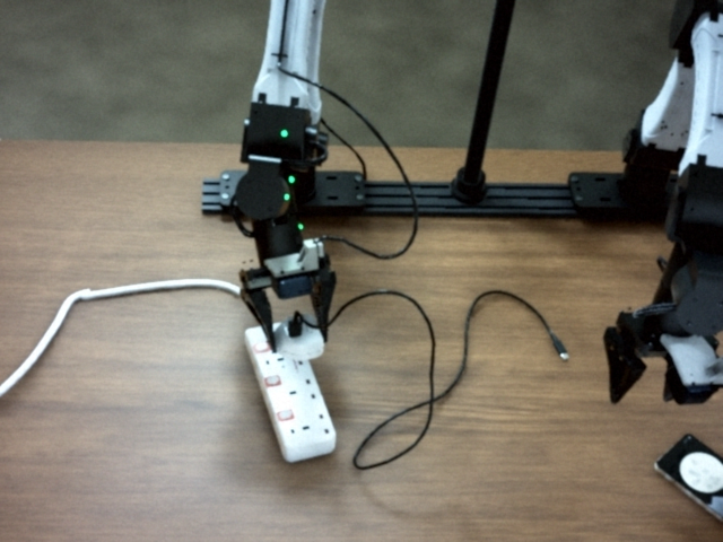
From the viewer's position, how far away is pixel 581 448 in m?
1.546

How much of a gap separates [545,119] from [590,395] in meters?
1.607

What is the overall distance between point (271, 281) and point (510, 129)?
1.717 meters

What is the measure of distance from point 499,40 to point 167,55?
171.9cm

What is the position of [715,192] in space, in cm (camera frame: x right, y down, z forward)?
(37.0, -8.2, 133.4)

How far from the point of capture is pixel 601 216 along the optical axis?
71.29 inches

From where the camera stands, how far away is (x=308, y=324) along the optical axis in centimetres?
145.9

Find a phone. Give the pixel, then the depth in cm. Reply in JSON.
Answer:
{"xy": [682, 460], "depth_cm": 153.6}

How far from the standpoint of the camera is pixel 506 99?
3.149m

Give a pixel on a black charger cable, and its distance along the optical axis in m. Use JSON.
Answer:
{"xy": [374, 293], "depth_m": 1.375}

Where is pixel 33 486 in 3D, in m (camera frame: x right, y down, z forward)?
(-0.375, 0.246, 1.459)

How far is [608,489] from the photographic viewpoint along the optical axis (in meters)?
1.510

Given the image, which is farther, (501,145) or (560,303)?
(501,145)

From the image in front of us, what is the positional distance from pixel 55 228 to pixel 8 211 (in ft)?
0.242

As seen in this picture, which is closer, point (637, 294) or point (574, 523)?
point (574, 523)

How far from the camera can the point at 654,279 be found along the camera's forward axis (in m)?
1.742

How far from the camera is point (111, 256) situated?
1701 mm

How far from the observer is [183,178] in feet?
5.935

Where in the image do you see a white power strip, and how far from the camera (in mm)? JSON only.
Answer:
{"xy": [297, 416], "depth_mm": 1513}

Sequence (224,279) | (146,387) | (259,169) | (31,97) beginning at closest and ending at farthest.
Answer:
(259,169)
(146,387)
(224,279)
(31,97)
